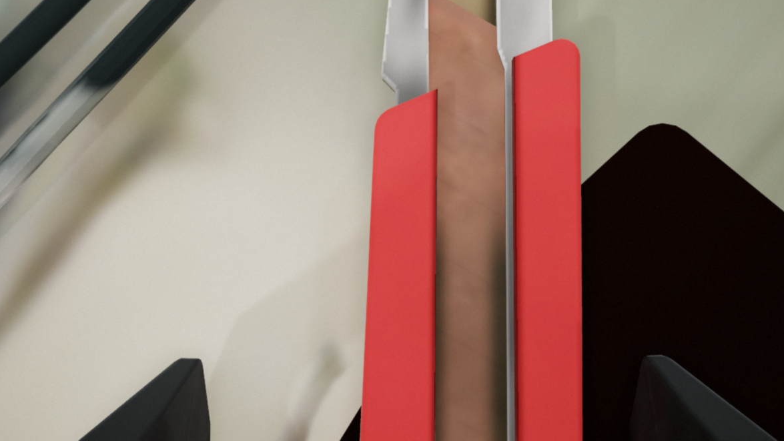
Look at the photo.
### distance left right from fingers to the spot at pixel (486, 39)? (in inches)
right: 0.4 inches

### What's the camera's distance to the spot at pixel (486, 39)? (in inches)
4.8 inches

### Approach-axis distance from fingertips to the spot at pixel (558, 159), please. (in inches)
0.6 inches

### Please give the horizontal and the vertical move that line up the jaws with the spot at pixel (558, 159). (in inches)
right: 0.7 inches / up: 1.0 inches

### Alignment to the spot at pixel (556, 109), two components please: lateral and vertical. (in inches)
right: 0.7 inches / up: 1.2 inches

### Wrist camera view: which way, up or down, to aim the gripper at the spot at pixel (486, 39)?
up

